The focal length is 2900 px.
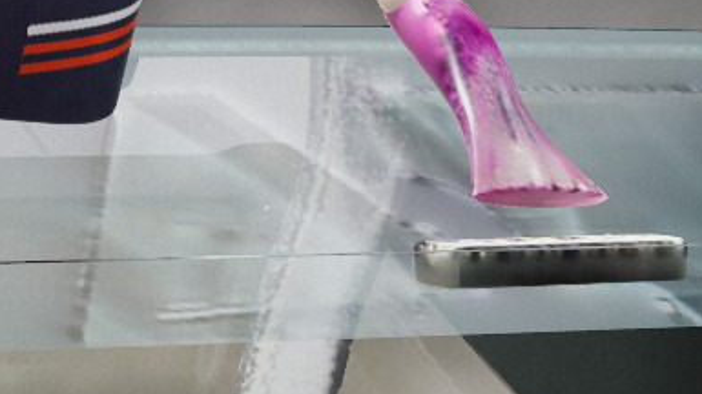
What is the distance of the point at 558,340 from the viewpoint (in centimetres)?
126.6

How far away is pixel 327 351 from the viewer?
1.727 feet

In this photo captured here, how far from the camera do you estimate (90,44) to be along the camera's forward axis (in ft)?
1.30

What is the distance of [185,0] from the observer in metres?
0.44

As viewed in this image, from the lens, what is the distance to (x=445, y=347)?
2.758ft

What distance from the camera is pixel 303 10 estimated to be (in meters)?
0.45

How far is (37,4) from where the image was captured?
0.39 m

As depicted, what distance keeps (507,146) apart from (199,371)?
0.49 meters

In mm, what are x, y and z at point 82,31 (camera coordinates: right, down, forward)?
(-37, -23, 396)

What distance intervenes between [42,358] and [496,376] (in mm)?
137

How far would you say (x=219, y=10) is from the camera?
0.45 metres

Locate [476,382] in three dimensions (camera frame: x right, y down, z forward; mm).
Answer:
(36, 53, 827)

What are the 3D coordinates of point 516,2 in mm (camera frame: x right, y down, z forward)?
(27, -31, 471)

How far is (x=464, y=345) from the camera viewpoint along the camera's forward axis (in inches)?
33.23

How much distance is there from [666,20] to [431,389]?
1.142ft
